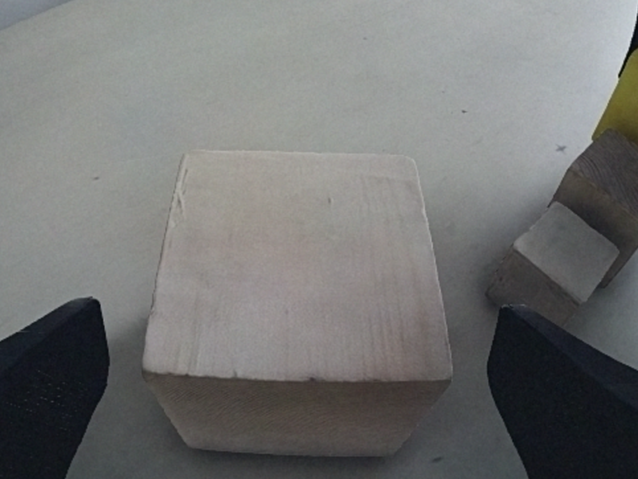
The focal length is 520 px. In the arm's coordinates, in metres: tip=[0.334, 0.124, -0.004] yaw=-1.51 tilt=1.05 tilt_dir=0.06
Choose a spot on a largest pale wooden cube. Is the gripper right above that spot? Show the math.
Largest pale wooden cube: at (318, 245)
Where the gripper would land: (301, 354)
Offset right in the image ~ 0.005 m
Offset up in the image ~ 0.035 m
Image right, in the arm's axes = (cos(yaw), sin(yaw)) = (cos(-1.51), sin(-1.51)) = (0.061, -0.998)
Image up, in the arm's axes = (-sin(yaw), cos(yaw)) = (0.998, 0.061)
Move = offset right * image right + offset up * image up = 0.005 * (0.061, -0.998) + 0.035 * (0.998, 0.061) = (0.035, -0.003) m
Target = tip + move = (0.334, 0.124) + (0.035, -0.003) = (0.369, 0.121) m
Length of the move = sqrt(0.035**2 + (-0.003)**2) = 0.035 m
Lined up (within 0.02 m)? 0.035 >= 0.02, so no
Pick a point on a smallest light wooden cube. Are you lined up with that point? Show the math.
Smallest light wooden cube: at (569, 273)
Where the gripper would land: (301, 354)
Offset right in the image ~ 0.110 m
Offset up in the image ~ 0.049 m
Image right, in the arm's axes = (cos(yaw), sin(yaw)) = (cos(-1.51), sin(-1.51)) = (0.061, -0.998)
Image up, in the arm's axes = (-sin(yaw), cos(yaw)) = (0.998, 0.061)
Move = offset right * image right + offset up * image up = 0.110 * (0.061, -0.998) + 0.049 * (0.998, 0.061) = (0.056, -0.107) m
Target = tip + move = (0.334, 0.124) + (0.056, -0.107) = (0.390, 0.017) m
Length of the move = sqrt(0.056**2 + (-0.107)**2) = 0.121 m
Lined up (within 0.02 m)? 0.121 >= 0.02, so no
